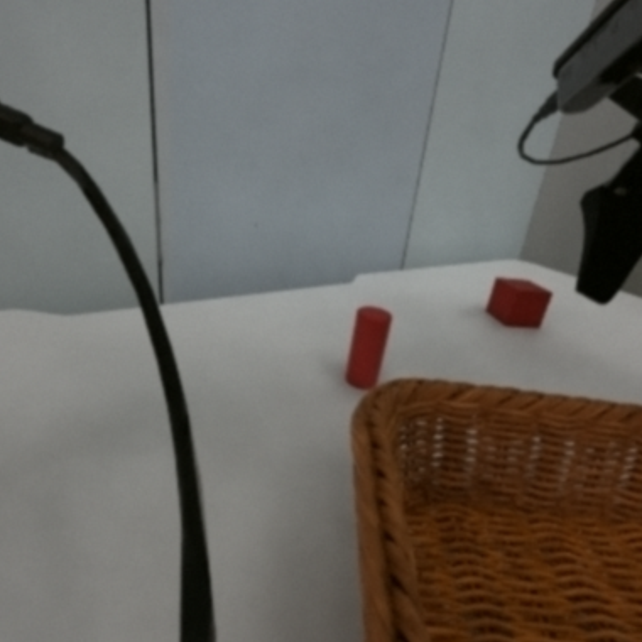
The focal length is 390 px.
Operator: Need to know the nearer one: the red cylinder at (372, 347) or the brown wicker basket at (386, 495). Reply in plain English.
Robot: That would be the brown wicker basket.
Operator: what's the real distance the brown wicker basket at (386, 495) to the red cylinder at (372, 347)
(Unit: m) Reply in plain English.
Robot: roughly 0.16 meters
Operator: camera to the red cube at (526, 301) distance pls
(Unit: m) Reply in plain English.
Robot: Roughly 0.45 meters.
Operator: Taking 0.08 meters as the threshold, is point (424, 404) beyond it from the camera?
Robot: yes
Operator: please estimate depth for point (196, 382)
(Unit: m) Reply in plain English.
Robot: It's 0.28 meters away.
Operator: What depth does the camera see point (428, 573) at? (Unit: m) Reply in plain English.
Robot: Roughly 0.17 meters from the viewpoint.
